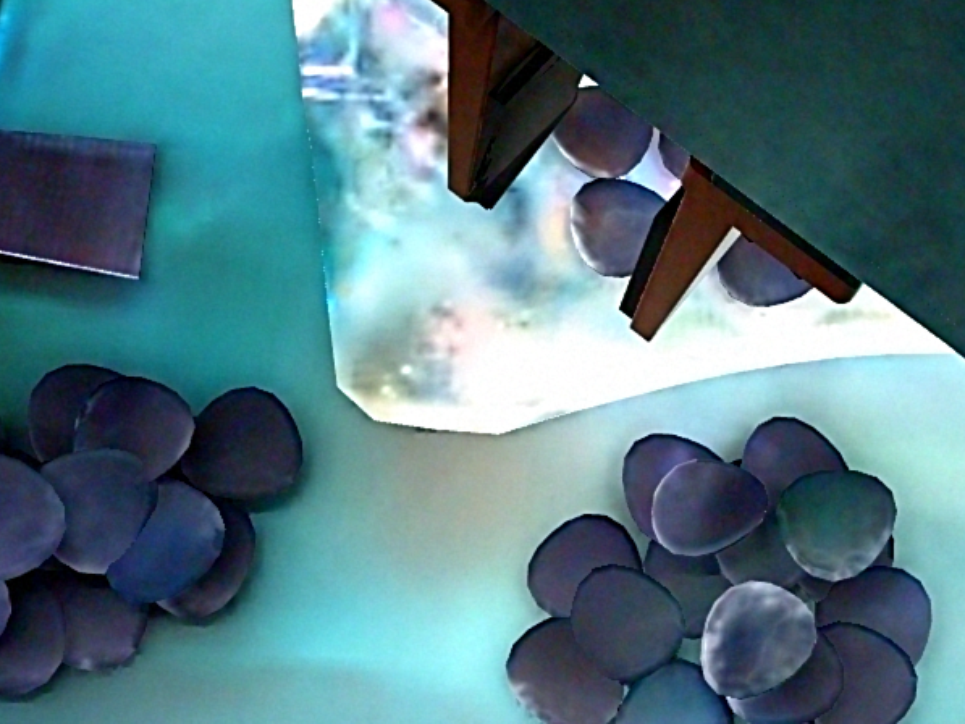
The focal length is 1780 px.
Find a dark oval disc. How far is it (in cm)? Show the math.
Location: (749, 568)
Edge pixels: (528, 570), (903, 570)
Apparent size = 903 - 528 = 375 px
True size ≈ 6.4 cm
Distance = focal length × true size / apparent size = 1780 × 6.4 / 375 = 30.4 cm
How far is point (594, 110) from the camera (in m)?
0.33
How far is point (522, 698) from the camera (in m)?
0.29
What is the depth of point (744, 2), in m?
0.19
